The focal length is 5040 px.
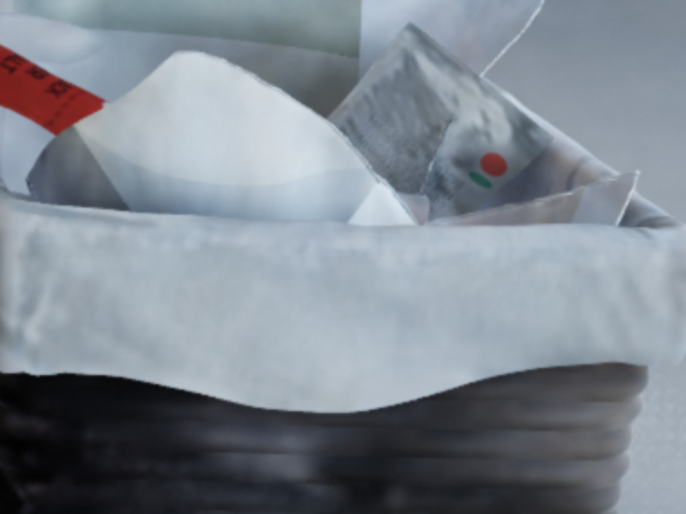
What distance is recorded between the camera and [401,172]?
1060 mm

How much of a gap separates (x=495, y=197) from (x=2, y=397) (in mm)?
160

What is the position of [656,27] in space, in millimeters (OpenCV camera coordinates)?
(103, -75, 1653)

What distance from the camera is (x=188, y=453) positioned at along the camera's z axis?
3.178 feet

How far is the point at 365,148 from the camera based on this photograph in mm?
1059

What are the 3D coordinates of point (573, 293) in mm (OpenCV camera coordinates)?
(44, 7, 972)

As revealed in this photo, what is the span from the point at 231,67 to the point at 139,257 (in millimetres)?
40

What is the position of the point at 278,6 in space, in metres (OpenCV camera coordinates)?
(-0.014, -0.056, 1.120)

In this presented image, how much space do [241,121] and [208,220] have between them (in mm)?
20

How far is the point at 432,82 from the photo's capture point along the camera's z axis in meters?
1.053

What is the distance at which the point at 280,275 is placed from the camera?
954 mm

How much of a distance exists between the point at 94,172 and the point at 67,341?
3.4 cm

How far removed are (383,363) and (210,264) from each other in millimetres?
41

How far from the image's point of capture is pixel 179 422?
966 millimetres

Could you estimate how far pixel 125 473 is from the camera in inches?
37.99

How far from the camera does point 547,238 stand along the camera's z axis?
3.179 ft

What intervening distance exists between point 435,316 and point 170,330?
0.052 metres

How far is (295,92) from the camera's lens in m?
1.117
